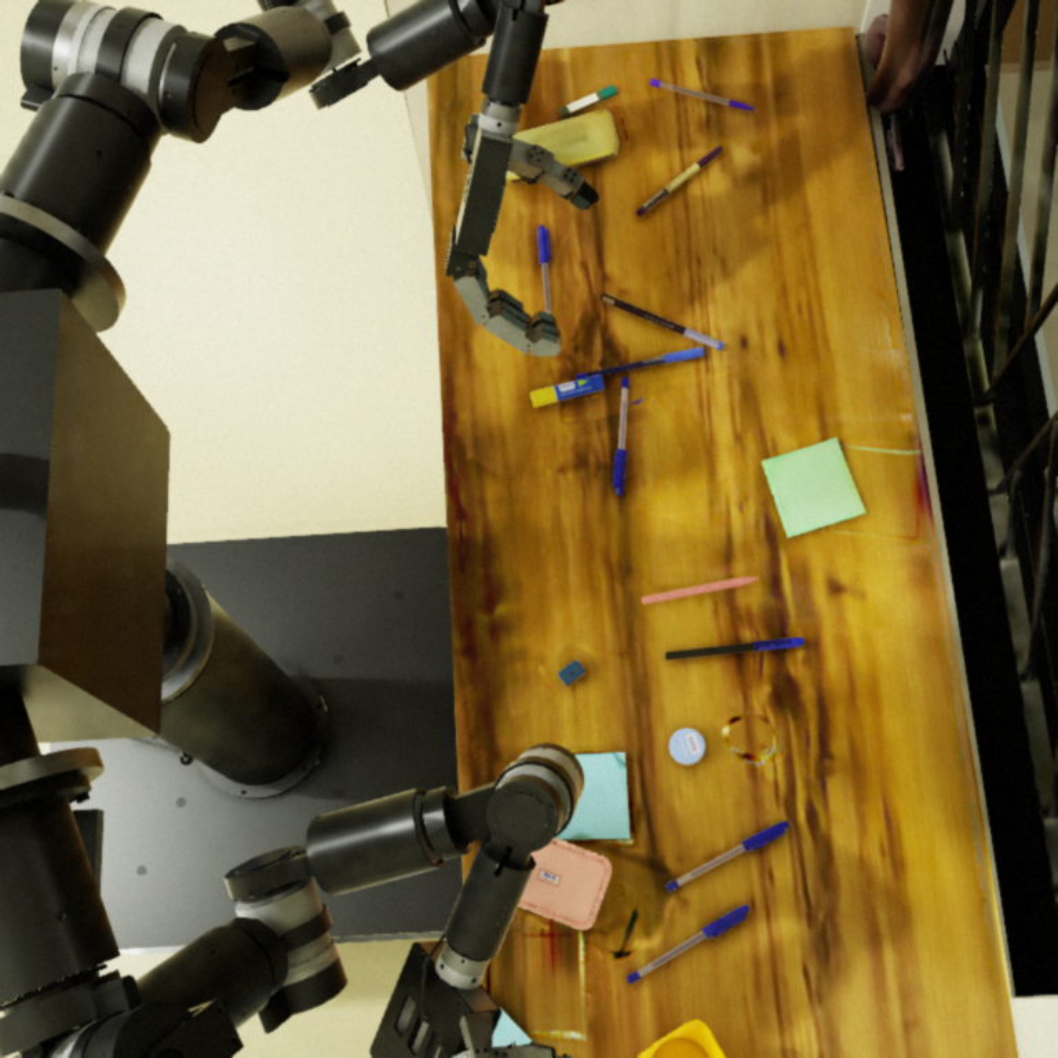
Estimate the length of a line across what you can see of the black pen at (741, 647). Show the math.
True size ≈ 15.2 cm
Opposite edges: (665, 655), (804, 641)
Size in the image = √((804 - 665)² + (655 - 641)²) = 140 px
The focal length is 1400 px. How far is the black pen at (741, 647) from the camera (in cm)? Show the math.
Distance = focal length · true size / size in the image = 1400 · 15.2 / 140 = 152.0 cm
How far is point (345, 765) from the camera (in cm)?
192.9
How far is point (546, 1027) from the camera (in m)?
1.43
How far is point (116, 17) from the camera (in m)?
1.21
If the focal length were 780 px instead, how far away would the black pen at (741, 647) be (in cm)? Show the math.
Distance = focal length · true size / size in the image = 780 · 15.2 / 140 = 84.7 cm
